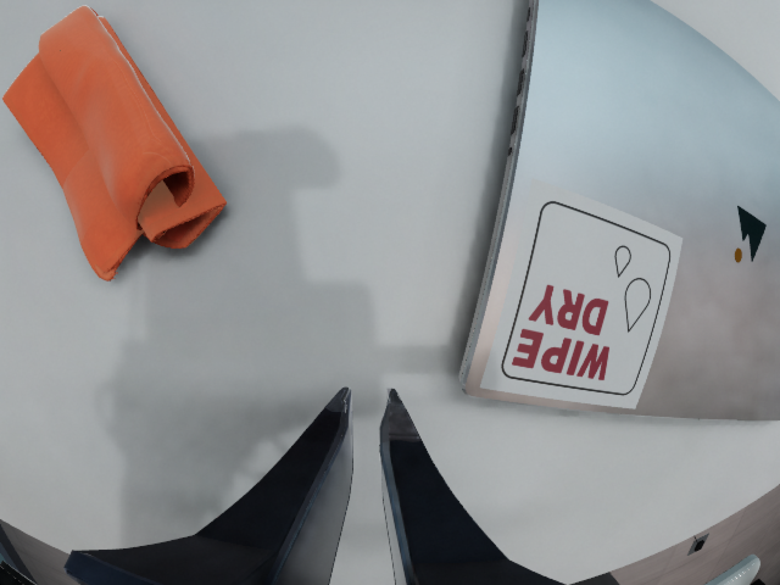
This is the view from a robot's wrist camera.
(1) Does the direction the gripper faces take it within 40 mm of the spot at (216, 252)? Answer yes or no.
Solution: no
(2) sideways offset the orange rag vs gripper
Solution: left: 122 mm
(3) In the direction the gripper is pointing, how far off is the orange rag?
Solution: 55 mm
(4) Before approaching the spot at (772, 277), how far must I move horizontally and vertically to be lined up?
Solution: right: 248 mm, then up: 16 mm
